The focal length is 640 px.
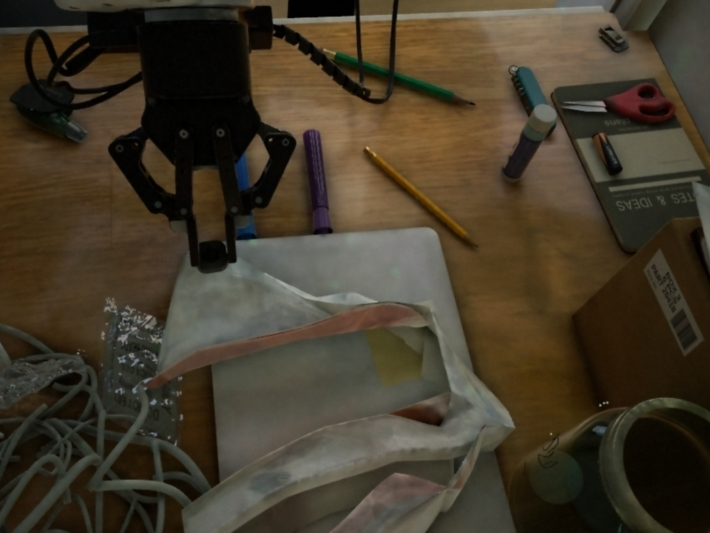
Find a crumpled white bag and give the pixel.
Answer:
(214,318)

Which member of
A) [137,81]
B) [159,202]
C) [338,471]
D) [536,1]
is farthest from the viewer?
[536,1]

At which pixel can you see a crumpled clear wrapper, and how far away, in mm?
(14,382), 490 mm

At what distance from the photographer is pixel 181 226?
478mm

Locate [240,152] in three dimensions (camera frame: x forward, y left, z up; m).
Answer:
(0.468, 0.084, 0.083)

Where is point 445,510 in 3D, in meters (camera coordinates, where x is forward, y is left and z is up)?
(0.489, -0.068, -0.184)

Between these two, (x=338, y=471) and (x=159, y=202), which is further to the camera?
(x=159, y=202)

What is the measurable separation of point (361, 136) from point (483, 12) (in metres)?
0.261

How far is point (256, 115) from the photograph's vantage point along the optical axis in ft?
1.516

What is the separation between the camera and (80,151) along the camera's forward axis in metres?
0.620

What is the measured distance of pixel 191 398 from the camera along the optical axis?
1.718ft

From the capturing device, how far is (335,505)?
47.9cm

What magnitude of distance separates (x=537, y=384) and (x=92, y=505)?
0.376 meters

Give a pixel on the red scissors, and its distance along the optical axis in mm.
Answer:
(633, 106), 719 mm

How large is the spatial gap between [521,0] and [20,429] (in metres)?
1.877

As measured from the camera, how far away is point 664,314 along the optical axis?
47.3 cm

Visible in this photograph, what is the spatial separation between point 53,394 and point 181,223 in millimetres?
179

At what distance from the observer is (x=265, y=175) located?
18.69 inches

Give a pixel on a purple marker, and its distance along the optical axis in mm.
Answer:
[314, 168], 625 mm

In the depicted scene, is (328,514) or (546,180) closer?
(328,514)

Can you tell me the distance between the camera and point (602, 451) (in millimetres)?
389
